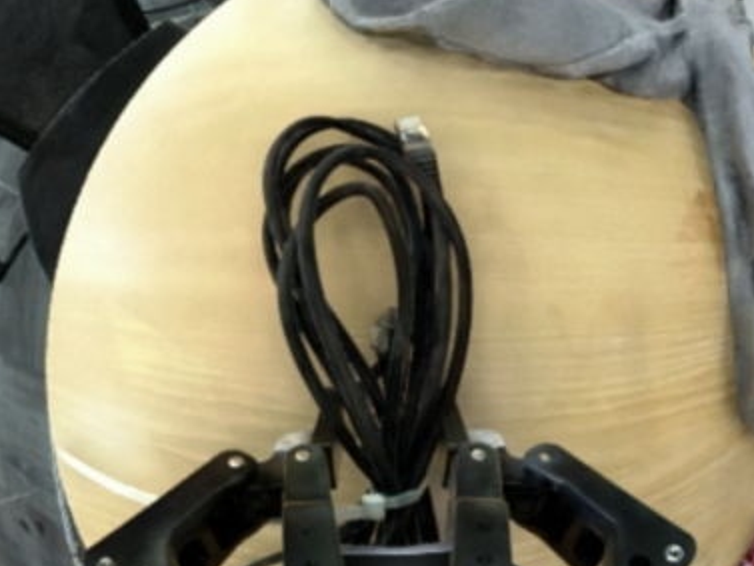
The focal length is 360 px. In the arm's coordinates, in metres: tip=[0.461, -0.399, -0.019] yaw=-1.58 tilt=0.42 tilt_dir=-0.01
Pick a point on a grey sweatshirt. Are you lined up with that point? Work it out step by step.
Grey sweatshirt: at (703, 33)
Spot straight below the gripper: (386, 401)
Gap right in the picture ≈ 0.247 m
Gap up in the picture ≈ 0.226 m
Picture right, in the arm's axes = (cos(yaw), sin(yaw)) = (cos(-1.58), sin(-1.58)) = (-0.009, -1.000)
Picture up, in the arm's axes = (-sin(yaw), cos(yaw)) = (1.000, -0.009)
Move = gap right × picture right + gap up × picture up = 0.247 × (-0.009, -1.000) + 0.226 × (1.000, -0.009) = (0.224, -0.249) m
Target = tip + move = (0.461, -0.399) + (0.224, -0.249) = (0.685, -0.648) m
Distance to move = √(0.224² + (-0.249)²) = 0.335 m
Lined up (within 0.02 m)? 0.335 ≥ 0.02, so no
